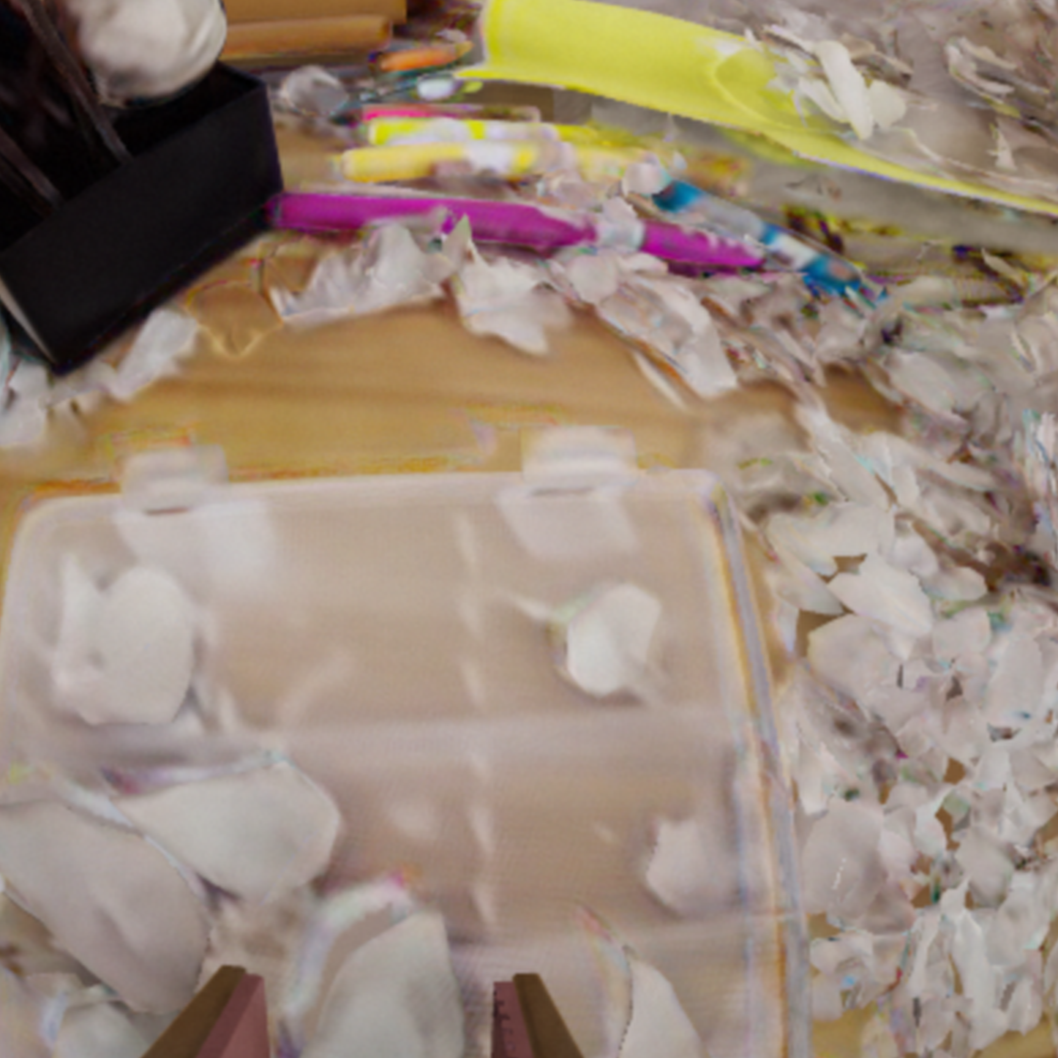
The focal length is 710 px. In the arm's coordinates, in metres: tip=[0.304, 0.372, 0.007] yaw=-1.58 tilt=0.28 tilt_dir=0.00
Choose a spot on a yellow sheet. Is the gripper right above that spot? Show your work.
Yellow sheet: pixel (576, 34)
Spot straight below the gripper: (380, 1024)
Offset right in the image ≈ 0.057 m
Offset up in the image ≈ 0.267 m
Image right, in the arm's axes = (cos(yaw), sin(yaw)) = (cos(-1.58), sin(-1.58)) = (-0.009, -1.000)
Image up, in the arm's axes = (-sin(yaw), cos(yaw)) = (1.000, -0.009)
Move = offset right × image right + offset up × image up = 0.057 × (-0.009, -1.000) + 0.267 × (1.000, -0.009) = (0.266, -0.059) m
Goal = tip + move = (0.304, 0.372) + (0.266, -0.059) = (0.570, 0.313) m
Length of the move = √(0.266² + (-0.059)²) = 0.272 m
Lined up (within 0.02 m)? 0.272 ≥ 0.02, so no
